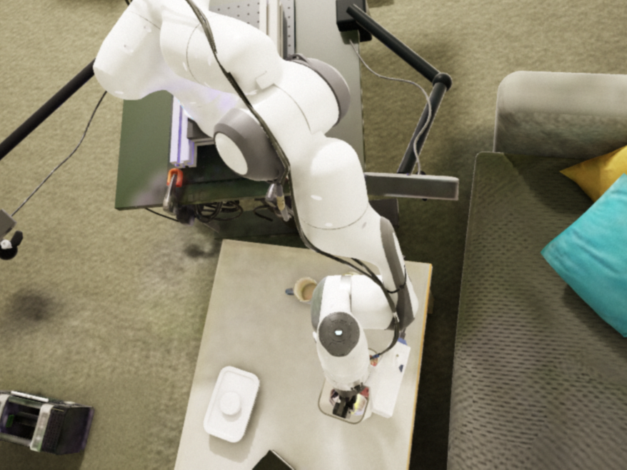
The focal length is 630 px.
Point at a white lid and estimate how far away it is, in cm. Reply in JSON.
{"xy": [238, 409], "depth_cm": 148.7}
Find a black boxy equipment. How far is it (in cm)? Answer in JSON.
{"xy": [60, 431], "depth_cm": 191.1}
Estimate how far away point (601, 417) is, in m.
1.372
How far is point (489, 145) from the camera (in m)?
2.051
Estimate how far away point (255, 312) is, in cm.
159.3
